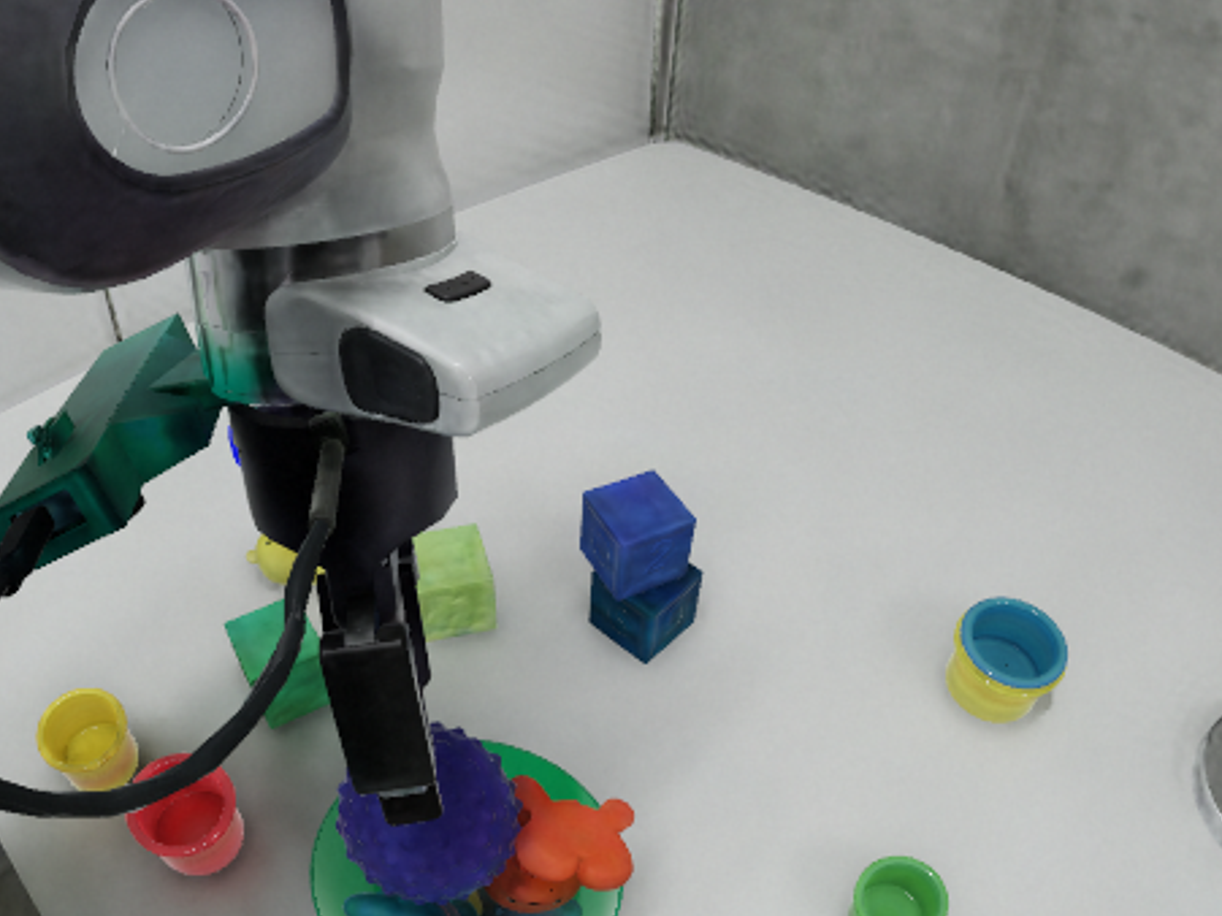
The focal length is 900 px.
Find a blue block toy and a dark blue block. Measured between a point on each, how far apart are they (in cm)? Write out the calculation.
Blue block toy: pixel (638, 521), depth ≈ 55.3 cm
Dark blue block: pixel (667, 605), depth ≈ 57.1 cm
Difference in the image plane ≈ 6.1 cm
Depth difference = 57.1 - 55.3 = 1.8 cm
Distance = √(difference in the image plane² + depth difference²) = √(6.1² + 1.8²) = 6.4 cm
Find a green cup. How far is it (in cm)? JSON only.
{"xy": [890, 895], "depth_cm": 45.4}
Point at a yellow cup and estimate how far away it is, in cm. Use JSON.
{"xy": [960, 678], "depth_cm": 57.0}
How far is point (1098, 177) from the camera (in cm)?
99.9
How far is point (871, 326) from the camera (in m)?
0.984
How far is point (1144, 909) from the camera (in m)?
0.445
